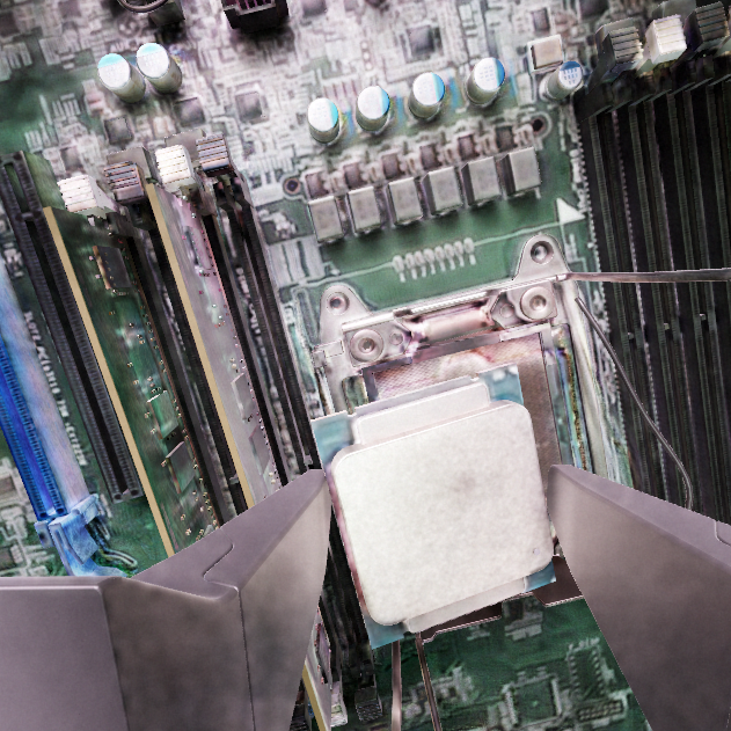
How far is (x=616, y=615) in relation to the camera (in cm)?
7.9

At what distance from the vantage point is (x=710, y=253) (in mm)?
134

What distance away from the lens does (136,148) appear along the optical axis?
120 millimetres

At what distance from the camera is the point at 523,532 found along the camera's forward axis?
0.338 ft

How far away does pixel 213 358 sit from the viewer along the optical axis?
0.104 meters

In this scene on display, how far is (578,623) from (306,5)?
192 millimetres

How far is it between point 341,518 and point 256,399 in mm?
46

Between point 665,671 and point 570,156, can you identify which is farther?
point 570,156

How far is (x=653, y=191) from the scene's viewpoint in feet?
0.416

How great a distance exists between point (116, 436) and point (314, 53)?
11.0cm

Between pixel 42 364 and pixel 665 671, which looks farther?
pixel 42 364

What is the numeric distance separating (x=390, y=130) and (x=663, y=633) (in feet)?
0.393

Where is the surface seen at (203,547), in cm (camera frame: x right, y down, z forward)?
(-2.2, 2.5, 6.6)

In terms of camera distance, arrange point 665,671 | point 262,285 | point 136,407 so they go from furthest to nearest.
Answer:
point 262,285
point 136,407
point 665,671

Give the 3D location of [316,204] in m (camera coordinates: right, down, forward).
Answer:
(-0.012, -0.040, 0.122)

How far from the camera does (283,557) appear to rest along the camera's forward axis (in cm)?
7.0

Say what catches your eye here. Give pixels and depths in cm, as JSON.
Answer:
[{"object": "ram module", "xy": [220, 334], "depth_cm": 11.4}, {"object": "silver processor", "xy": [457, 481], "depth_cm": 9.8}]

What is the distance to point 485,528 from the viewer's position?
0.332ft
